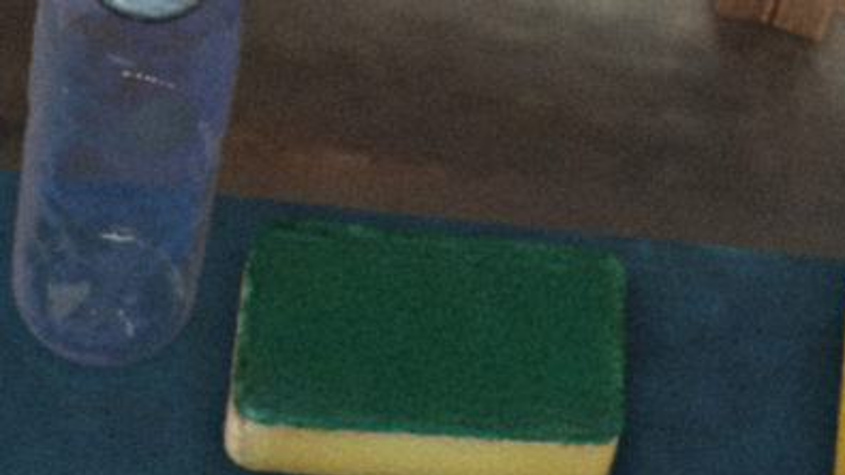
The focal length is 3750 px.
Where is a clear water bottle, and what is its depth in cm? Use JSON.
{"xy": [105, 255], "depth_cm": 99.9}
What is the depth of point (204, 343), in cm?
106.4
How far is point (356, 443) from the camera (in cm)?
103.5
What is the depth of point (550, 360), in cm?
105.0
